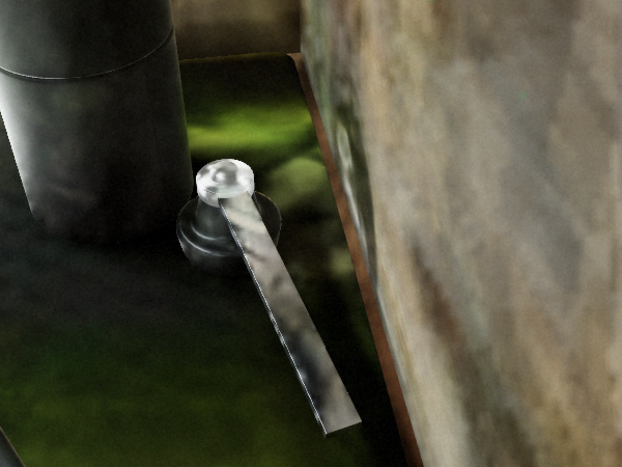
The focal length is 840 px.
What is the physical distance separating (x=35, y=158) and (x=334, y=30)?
0.08 meters

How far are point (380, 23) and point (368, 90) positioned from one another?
0.02 meters

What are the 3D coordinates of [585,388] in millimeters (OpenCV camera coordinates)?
(27, 15, 84)

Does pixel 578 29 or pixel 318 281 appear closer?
pixel 578 29

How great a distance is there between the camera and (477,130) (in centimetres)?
10.8

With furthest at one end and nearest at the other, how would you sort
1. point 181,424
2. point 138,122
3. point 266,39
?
point 266,39
point 138,122
point 181,424

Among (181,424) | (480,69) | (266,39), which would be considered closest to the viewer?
(480,69)

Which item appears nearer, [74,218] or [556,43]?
[556,43]

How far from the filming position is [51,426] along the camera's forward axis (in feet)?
0.55

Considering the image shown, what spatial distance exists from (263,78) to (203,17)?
1.05 inches

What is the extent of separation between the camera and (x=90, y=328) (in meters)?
0.19

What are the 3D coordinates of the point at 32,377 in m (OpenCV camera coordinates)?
(-0.059, 0.030, 0.176)

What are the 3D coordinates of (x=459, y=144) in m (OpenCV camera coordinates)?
(0.020, -0.012, 0.116)

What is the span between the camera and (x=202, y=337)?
0.18 metres

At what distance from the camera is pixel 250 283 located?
19.6 centimetres

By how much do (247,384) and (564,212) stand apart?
4.06 inches

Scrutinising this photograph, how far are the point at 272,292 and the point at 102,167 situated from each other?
0.174 feet

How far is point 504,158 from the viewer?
100 mm

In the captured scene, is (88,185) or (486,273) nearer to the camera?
(486,273)

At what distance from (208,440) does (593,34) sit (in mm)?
115

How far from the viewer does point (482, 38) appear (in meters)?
0.10

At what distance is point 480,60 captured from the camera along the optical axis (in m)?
0.10

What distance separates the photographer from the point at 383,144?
16.6 centimetres
